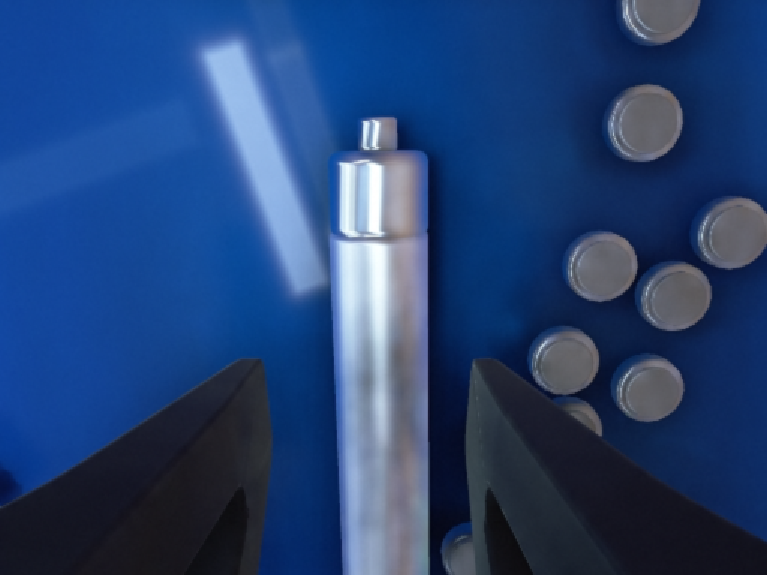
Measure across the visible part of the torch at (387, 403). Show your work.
Actual size ≈ 1.2 cm
Edges: (335, 403), (428, 403)
Apparent size = 428 - 335 = 93 px
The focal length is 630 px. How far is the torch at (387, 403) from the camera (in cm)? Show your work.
Distance from the camera = focal length × actual size / apparent size = 630 × 1.2 / 93 = 8.1 cm
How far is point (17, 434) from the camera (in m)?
0.09
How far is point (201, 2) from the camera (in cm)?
8.0
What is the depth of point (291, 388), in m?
0.09
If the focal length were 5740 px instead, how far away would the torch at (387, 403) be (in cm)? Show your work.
Distance from the camera = focal length × actual size / apparent size = 5740 × 1.2 / 93 = 74.1 cm
